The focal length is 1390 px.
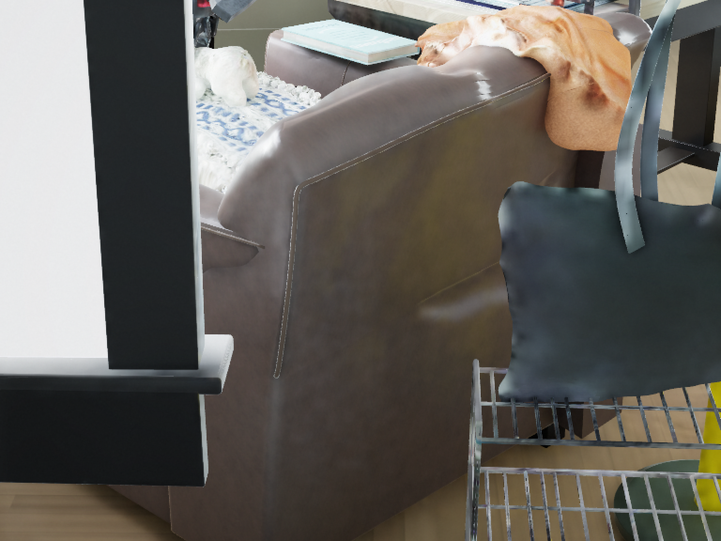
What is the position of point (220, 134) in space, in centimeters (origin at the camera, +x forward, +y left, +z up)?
(237.8, 24.0, 23.2)

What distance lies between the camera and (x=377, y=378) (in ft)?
7.114

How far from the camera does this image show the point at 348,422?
2.156 meters

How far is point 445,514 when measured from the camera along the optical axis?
249.4 cm

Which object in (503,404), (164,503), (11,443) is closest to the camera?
(11,443)

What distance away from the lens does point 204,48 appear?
8.195 ft

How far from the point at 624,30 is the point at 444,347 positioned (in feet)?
1.997

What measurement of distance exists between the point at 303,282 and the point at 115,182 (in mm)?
303

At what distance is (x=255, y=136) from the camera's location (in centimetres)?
239.5

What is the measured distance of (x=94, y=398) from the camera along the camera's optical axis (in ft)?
6.041

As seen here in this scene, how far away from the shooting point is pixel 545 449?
8.832ft

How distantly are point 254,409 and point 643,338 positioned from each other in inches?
22.37

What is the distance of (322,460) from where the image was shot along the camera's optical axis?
214.5cm

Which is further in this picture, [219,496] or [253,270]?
[219,496]

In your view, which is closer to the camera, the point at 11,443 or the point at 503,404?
the point at 11,443

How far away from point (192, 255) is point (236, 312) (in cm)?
24.6

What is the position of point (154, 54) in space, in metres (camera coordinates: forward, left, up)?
(1.675, 0.248, 0.259)

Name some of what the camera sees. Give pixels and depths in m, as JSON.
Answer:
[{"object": "orange blanket", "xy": [596, 59], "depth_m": 2.195}, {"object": "plush toy", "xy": [219, 67], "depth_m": 2.442}, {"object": "wire basket", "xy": [475, 488], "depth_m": 1.988}, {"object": "dark tote bag", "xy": [630, 315], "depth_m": 1.899}]
